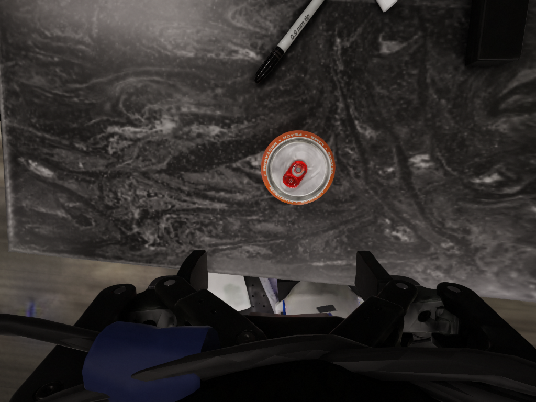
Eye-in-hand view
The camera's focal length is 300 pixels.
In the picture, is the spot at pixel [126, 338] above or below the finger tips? Below
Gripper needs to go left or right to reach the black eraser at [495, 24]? Right
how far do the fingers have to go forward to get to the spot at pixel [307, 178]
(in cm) About 7.8 cm
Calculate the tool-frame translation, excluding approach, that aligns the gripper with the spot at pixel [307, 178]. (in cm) Right 2.5 cm, then up 4.0 cm
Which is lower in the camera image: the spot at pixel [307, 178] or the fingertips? The fingertips
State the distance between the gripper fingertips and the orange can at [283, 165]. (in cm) About 9.4 cm
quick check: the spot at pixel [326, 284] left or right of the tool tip Right
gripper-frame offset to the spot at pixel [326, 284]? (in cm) Right 10.4 cm, then down 20.2 cm, then forward 34.8 cm
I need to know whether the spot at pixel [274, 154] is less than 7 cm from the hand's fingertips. No
